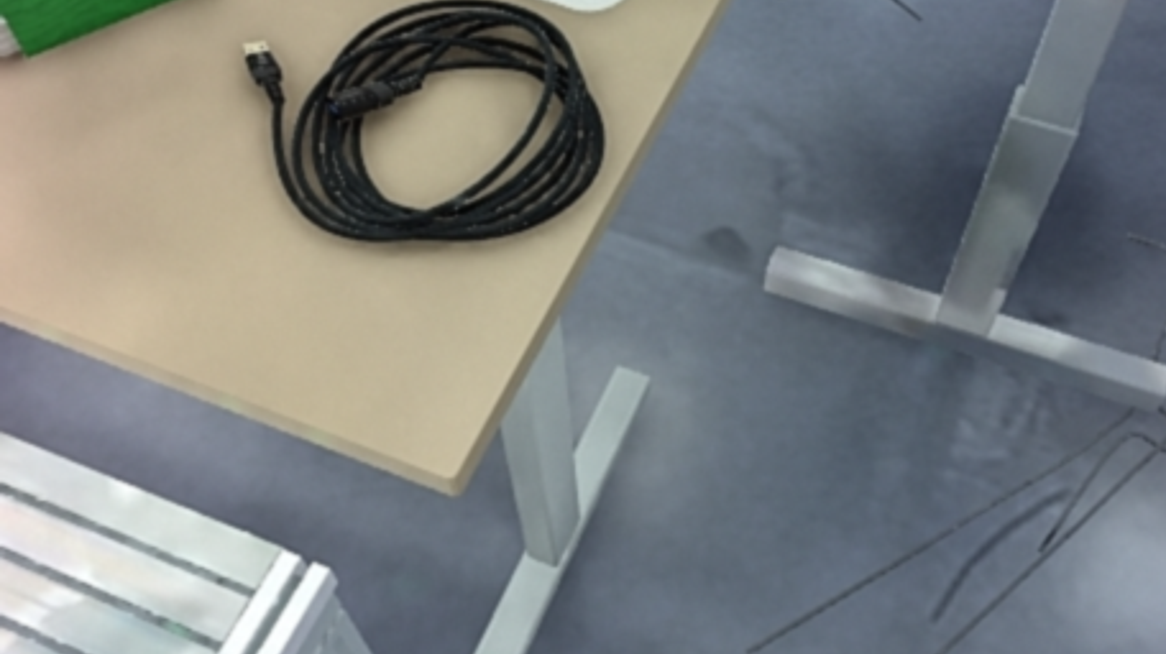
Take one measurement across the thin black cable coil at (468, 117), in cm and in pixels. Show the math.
Actual span ≈ 15.8 cm
Edges: (276, 163), (587, 90)
Apparent span = √((587 - 276)² + (163 - 90)²) = 319 px
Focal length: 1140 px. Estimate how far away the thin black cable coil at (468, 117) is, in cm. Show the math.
Distance = focal length · actual span / apparent span = 1140 · 15.8 / 319 = 56.5 cm
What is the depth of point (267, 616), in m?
0.589
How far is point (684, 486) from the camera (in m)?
1.429
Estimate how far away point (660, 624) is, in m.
1.331
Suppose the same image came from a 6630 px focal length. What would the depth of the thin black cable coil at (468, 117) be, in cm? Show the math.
Distance = focal length · actual span / apparent span = 6630 · 15.8 / 319 = 328.4 cm
